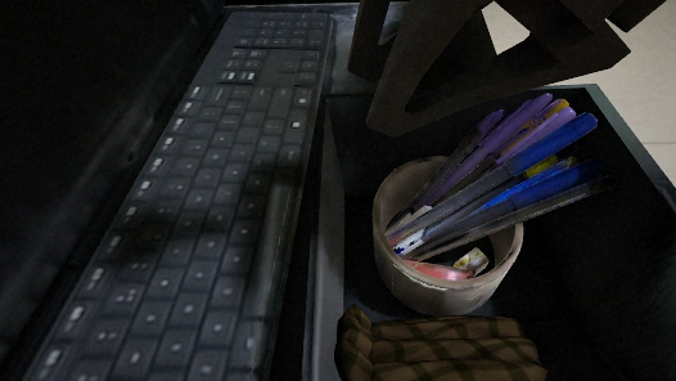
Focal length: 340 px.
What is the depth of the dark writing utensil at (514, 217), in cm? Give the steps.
True size ≈ 12.5 cm
Endpoints: (407, 259), (615, 178)
Size in the image = √((615 − 407)² + (259 − 178)²) = 223 px
Distance from the camera = focal length × true size ÷ size in the image = 340 × 12.5 ÷ 223 = 19.1 cm
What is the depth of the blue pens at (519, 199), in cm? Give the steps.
True size ≈ 10.5 cm
Endpoints: (427, 239), (604, 164)
Size in the image = √((604 − 427)² + (239 − 164)²) = 192 px
Distance from the camera = focal length × true size ÷ size in the image = 340 × 10.5 ÷ 192 = 18.6 cm
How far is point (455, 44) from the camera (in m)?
0.410
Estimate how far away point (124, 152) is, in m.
0.282
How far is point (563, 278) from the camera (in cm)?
22.0
